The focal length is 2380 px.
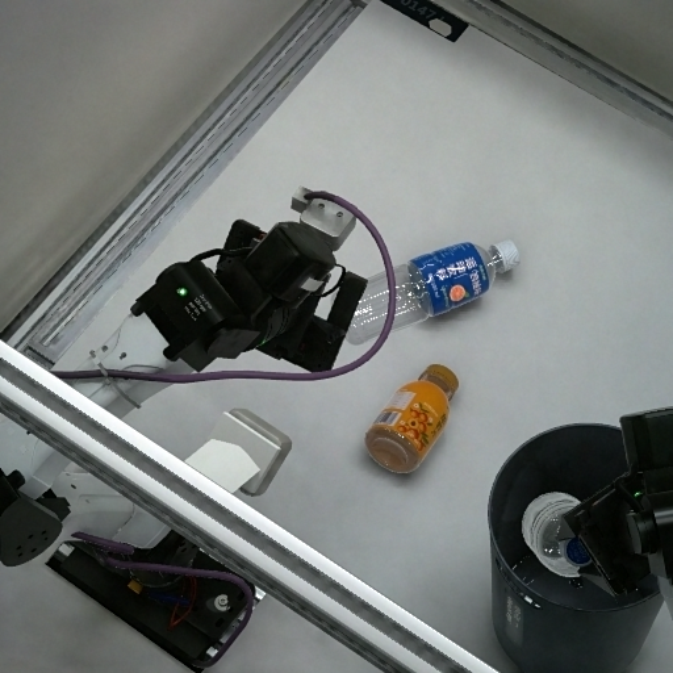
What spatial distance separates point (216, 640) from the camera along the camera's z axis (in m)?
2.386

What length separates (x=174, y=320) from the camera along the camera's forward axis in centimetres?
201.4

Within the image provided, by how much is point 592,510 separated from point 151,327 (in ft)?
1.322

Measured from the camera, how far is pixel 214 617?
7.835 ft

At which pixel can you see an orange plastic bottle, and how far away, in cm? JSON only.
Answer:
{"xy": [401, 450], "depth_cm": 244.8}

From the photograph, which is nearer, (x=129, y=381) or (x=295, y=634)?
(x=129, y=381)

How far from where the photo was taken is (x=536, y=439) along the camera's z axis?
88.24 inches

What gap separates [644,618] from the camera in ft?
7.311

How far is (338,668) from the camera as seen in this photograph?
93.82 inches

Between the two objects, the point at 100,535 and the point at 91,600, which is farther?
the point at 91,600

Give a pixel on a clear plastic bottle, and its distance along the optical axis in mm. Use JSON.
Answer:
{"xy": [434, 276], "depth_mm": 2532}

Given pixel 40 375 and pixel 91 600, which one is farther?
pixel 91 600

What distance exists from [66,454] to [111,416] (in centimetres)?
3.9

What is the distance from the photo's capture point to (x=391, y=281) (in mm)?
2098

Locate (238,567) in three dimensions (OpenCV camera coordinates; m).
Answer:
(-0.057, 0.134, 1.383)

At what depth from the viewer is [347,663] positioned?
7.827 feet

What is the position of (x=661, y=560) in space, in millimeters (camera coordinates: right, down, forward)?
(251, 173, 1833)

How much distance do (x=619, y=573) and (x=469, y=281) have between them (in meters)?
0.600

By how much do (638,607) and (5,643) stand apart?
2.140 ft
